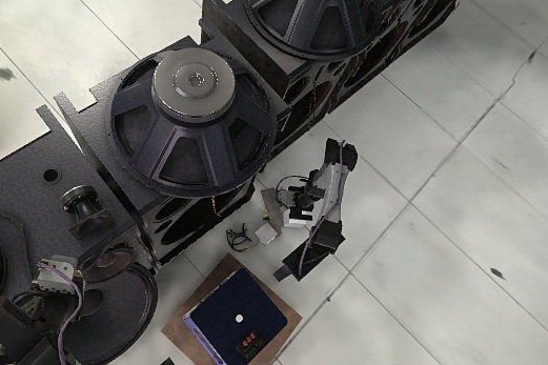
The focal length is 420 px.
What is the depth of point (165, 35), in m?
2.292
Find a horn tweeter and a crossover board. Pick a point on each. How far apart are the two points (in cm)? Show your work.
Horn tweeter: pixel (79, 202), depth: about 95.5 cm
Crossover board: pixel (248, 348), depth: about 139.1 cm
Gap in the image plane: about 65.5 cm
Depth gap = 139.1 - 95.5 = 43.6 cm
Distance = sqrt(gap in the image plane^2 + depth gap^2) = sqrt(65.5^2 + 43.6^2) = 78.7 cm
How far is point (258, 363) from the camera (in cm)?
164.4
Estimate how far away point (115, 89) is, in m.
1.136
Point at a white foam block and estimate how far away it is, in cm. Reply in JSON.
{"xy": [267, 229], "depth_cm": 185.7}
